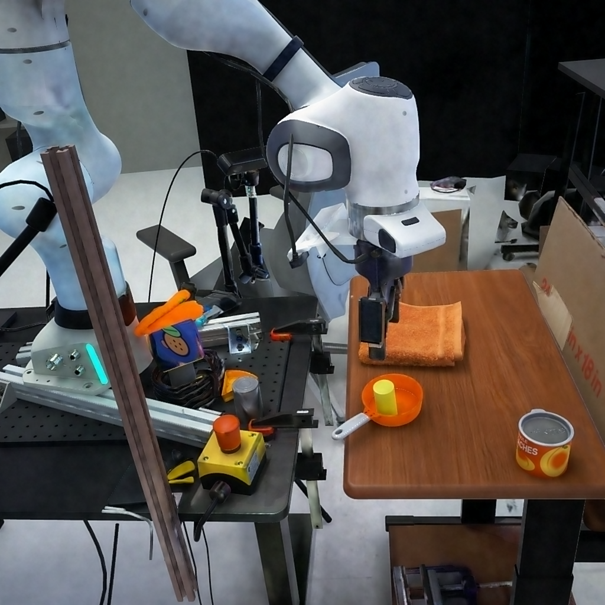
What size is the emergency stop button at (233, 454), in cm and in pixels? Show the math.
Physical size ≈ 10.3 cm
Edges: (216, 496), (244, 430)
Size in the image = √((244 - 216)² + (496 - 430)²) = 72 px
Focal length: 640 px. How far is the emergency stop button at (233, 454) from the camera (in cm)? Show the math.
Depth = focal length · physical size / size in the image = 640 · 10.3 / 72 = 91.6 cm
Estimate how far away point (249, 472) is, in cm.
88.1
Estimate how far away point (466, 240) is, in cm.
257.8
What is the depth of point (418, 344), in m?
1.066
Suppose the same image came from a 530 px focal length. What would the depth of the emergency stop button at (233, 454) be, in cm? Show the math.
Depth = focal length · physical size / size in the image = 530 · 10.3 / 72 = 75.8 cm
